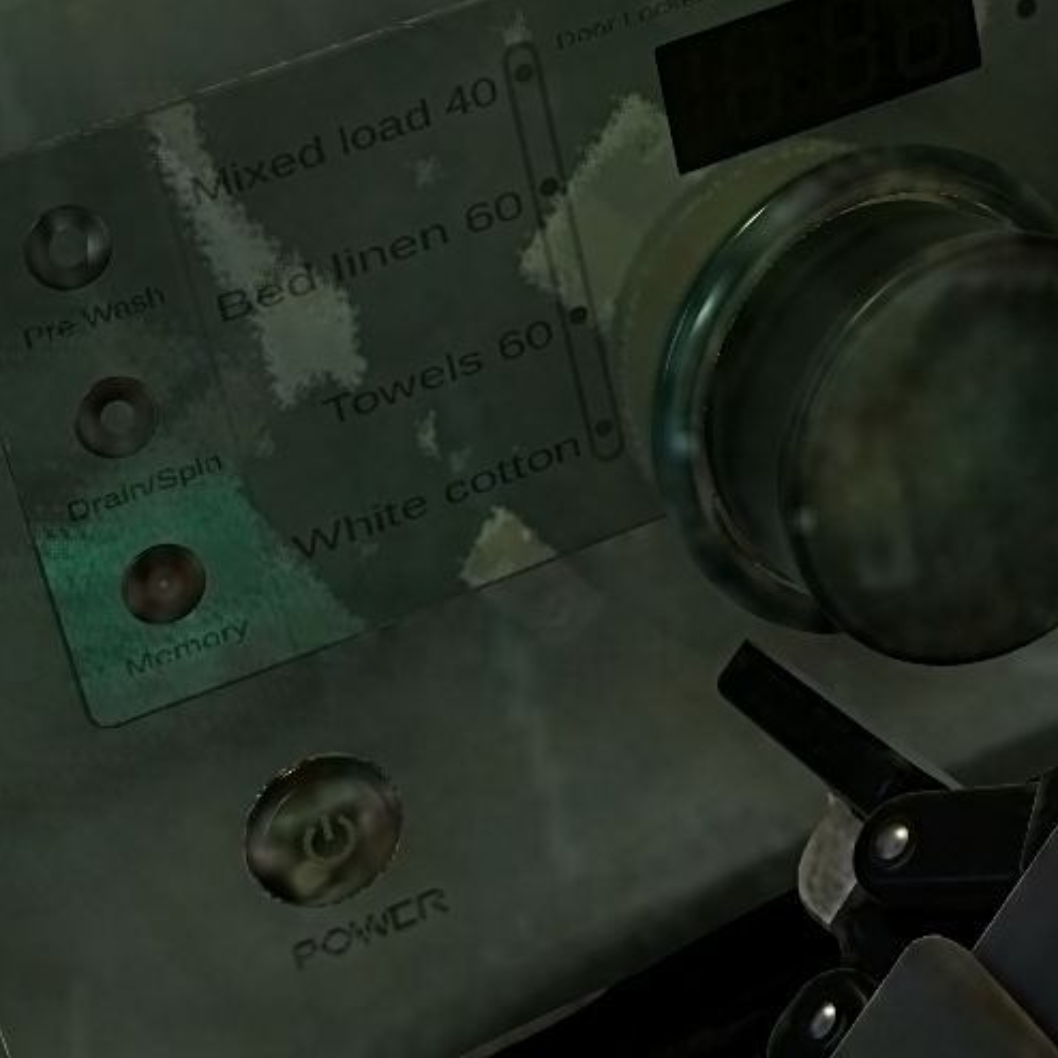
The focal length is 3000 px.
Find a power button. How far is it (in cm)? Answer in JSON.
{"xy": [345, 814], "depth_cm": 33.7}
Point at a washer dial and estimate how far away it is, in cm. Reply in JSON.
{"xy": [868, 472], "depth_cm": 32.3}
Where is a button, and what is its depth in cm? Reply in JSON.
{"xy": [33, 247], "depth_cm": 30.3}
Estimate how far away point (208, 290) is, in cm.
31.2
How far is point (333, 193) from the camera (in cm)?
31.4
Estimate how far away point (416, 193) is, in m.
0.318
